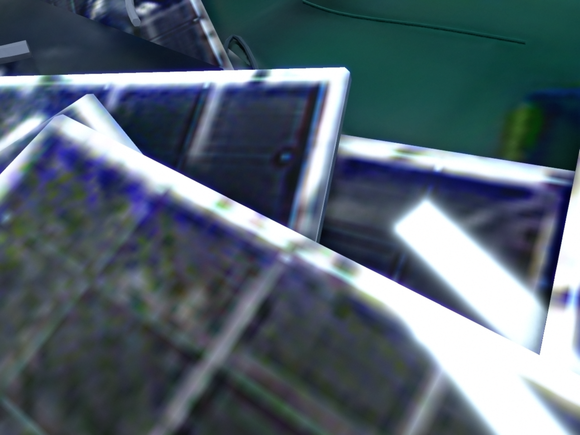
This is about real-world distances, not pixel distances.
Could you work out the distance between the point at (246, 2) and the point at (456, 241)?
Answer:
Approximately 20.4 centimeters.
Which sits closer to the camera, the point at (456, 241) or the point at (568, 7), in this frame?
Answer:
The point at (456, 241).
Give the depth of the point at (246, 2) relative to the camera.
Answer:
Approximately 28.4 centimeters.
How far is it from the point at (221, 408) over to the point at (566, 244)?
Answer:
Approximately 9.2 centimeters.
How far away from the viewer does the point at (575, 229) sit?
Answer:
Approximately 12.8 centimeters.
